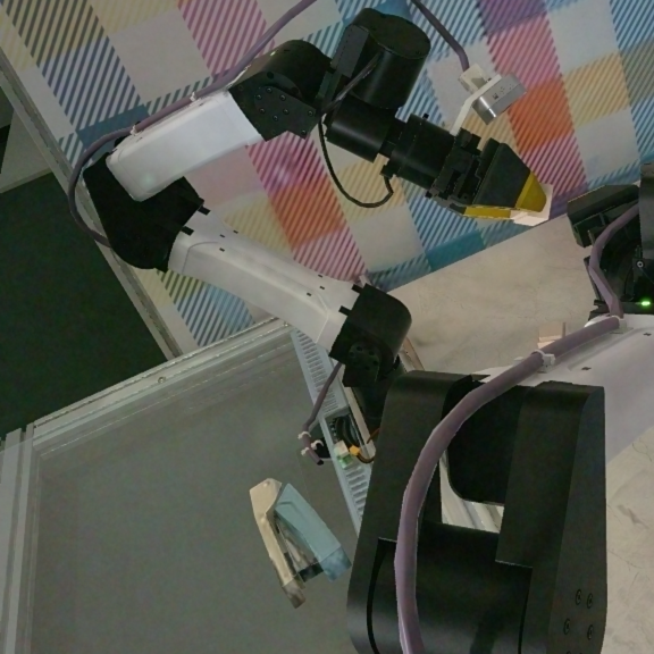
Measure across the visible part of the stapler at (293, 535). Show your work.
Physical size ≈ 6.0 cm
Opposite edges: (268, 552), (320, 518)
Apparent size = √((320 − 268)² + (552 − 518)²) = 62 px
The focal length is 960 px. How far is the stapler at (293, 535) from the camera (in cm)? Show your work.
Depth = focal length × physical size / apparent size = 960 × 6.0 / 62 = 92.9 cm
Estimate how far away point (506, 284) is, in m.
1.252
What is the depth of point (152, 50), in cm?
114.1
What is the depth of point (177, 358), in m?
1.357
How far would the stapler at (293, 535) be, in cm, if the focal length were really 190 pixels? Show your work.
Depth = focal length × physical size / apparent size = 190 × 6.0 / 62 = 18.4 cm
